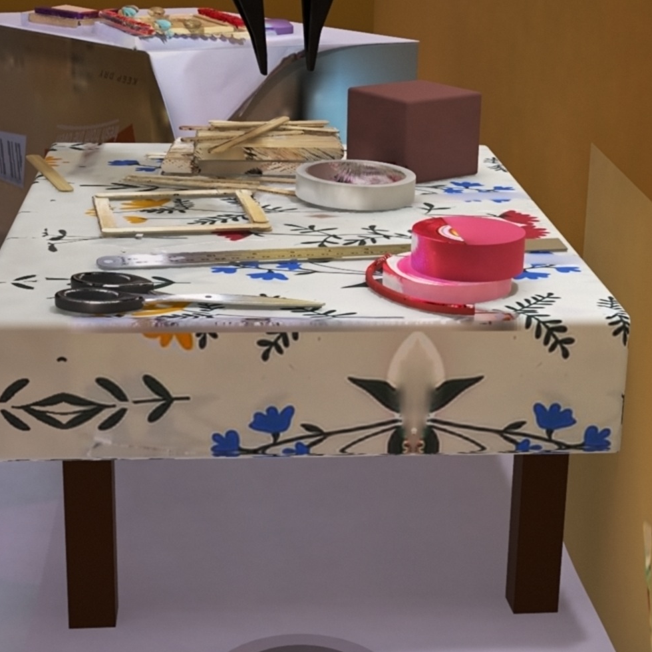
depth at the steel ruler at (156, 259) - 1.01 metres
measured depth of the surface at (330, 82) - 1.60 metres
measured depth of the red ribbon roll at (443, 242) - 0.94 metres
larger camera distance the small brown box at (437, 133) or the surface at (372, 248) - the small brown box at (437, 133)
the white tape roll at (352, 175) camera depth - 1.24 metres
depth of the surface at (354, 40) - 1.61 metres
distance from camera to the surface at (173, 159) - 1.25 metres
